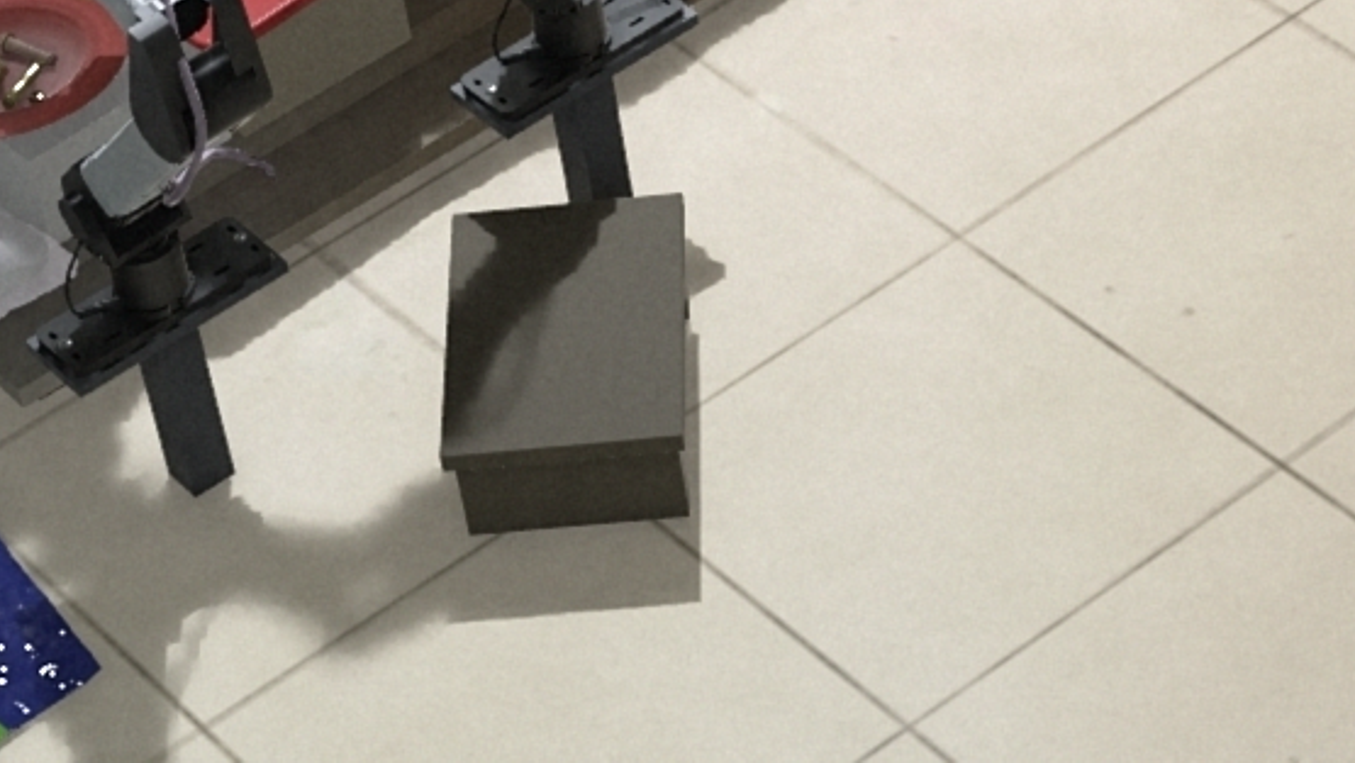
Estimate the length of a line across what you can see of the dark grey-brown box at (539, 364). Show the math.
True span ≈ 20.2 cm
Edges: (444, 364), (684, 364)
Span in pixels = 684 - 444 = 240 px
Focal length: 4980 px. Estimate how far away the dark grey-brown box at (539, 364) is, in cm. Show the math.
Distance from the camera = focal length * true span / span in pixels = 4980 * 20.2 / 240 = 419.1 cm
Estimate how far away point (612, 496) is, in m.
4.10
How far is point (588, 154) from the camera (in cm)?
432.7
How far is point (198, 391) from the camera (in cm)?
415.9
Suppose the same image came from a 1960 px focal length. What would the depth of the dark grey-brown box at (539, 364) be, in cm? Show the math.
Distance from the camera = focal length * true span / span in pixels = 1960 * 20.2 / 240 = 165.0 cm
